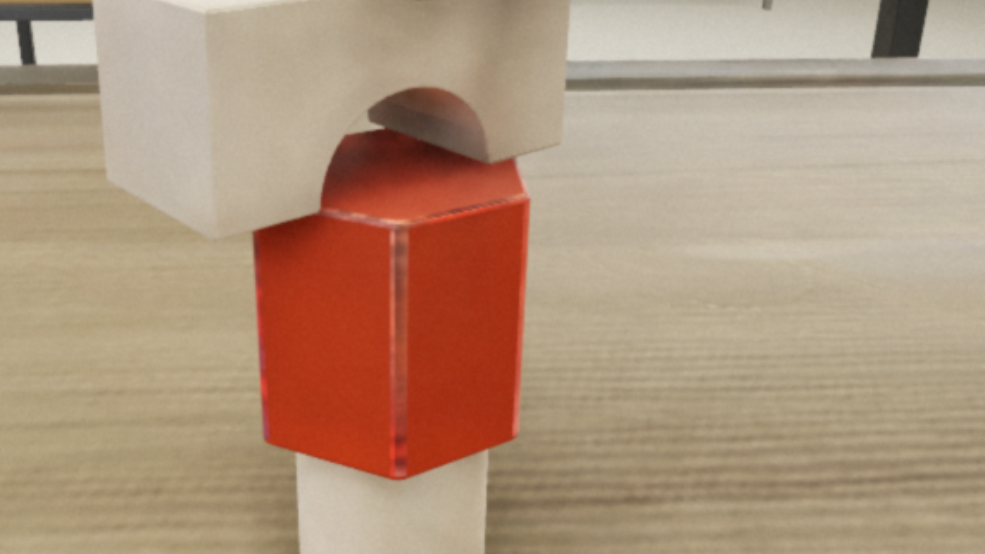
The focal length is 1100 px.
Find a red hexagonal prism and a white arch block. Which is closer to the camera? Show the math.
Red hexagonal prism: pixel (356, 358), depth ~ 15.3 cm
White arch block: pixel (194, 100), depth ~ 13.1 cm
Depths: 13.1 < 15.3
Closer to the camera: white arch block
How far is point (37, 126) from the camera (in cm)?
42.7
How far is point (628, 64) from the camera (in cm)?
51.7
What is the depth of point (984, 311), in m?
0.289
